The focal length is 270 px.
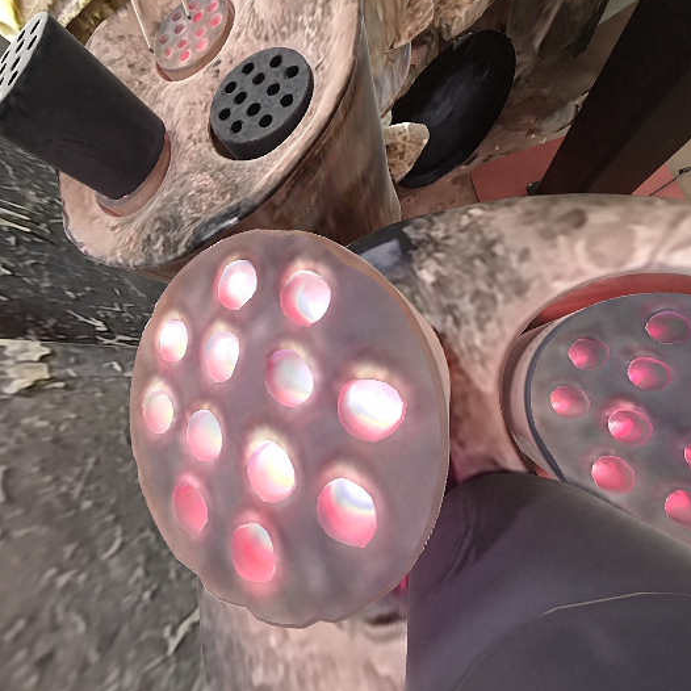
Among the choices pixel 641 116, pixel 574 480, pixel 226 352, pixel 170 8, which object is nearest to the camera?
pixel 226 352

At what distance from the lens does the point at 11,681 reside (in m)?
0.17

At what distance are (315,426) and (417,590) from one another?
0.246 feet

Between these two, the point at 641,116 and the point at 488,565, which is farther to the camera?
the point at 641,116

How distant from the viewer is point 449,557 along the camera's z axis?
0.299 feet

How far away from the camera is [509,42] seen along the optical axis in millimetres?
659

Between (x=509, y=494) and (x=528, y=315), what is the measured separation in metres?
0.08

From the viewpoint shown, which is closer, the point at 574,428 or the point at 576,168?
the point at 574,428

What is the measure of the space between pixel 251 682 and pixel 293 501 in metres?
0.17

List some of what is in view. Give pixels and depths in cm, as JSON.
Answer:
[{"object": "black pan", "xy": [474, 80], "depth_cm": 72.4}, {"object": "glowing grey briquette", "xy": [202, 34], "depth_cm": 24.3}, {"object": "black briquette", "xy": [280, 82], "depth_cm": 20.7}]

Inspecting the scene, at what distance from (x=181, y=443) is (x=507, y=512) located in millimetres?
101

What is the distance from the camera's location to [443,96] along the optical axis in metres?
0.72

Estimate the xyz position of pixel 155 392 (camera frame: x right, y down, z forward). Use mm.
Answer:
(-63, 14, 86)

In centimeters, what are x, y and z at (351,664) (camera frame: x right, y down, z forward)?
(0.0, 14.4, 14.5)

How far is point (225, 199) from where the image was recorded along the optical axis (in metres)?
0.20

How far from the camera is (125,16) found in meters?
0.26

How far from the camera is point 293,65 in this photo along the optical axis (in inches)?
8.09

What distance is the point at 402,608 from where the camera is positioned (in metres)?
0.14
